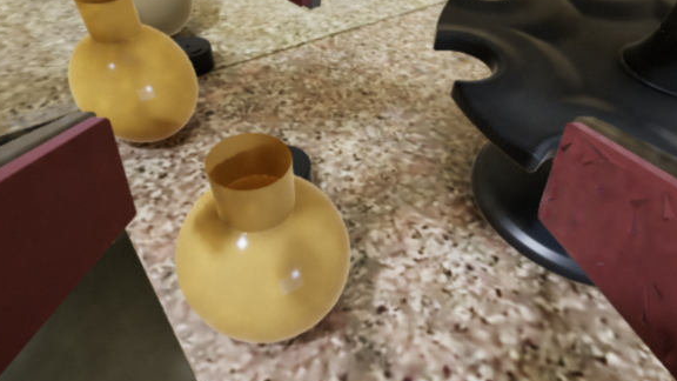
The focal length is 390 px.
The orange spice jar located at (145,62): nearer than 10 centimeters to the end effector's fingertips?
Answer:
No
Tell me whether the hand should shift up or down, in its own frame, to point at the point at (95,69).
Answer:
Down
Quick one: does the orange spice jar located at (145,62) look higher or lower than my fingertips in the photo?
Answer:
Higher
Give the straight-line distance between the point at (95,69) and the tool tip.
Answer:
About 23.3 centimeters
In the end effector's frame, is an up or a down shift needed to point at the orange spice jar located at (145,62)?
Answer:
Down
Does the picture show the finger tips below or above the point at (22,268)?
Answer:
Above
